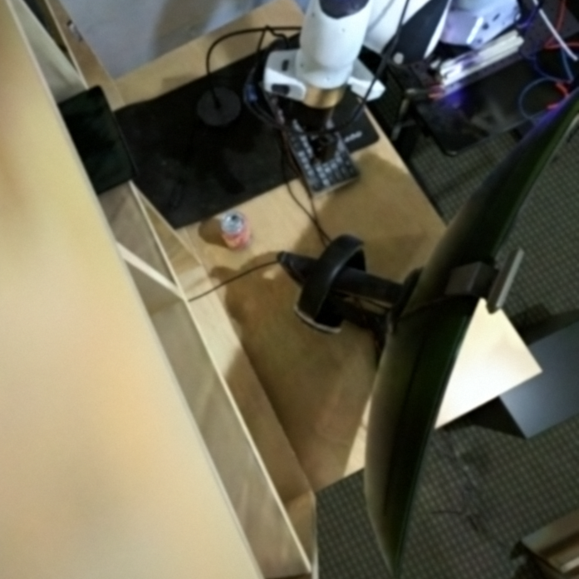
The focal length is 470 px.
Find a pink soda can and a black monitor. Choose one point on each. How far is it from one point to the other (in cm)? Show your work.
Pink soda can: pixel (237, 227), depth ≈ 108.6 cm
Black monitor: pixel (491, 219), depth ≈ 62.4 cm
Gap across the image ≈ 36.0 cm
Depth gap = 108.6 − 62.4 = 46.2 cm
Distance = √(gap across the image² + depth gap²) = √(36.0² + 46.2²) = 58.6 cm
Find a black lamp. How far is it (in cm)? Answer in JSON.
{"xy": [222, 105], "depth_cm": 126.9}
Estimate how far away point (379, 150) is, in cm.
122.2
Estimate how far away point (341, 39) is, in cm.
62.4
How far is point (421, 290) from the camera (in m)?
0.69
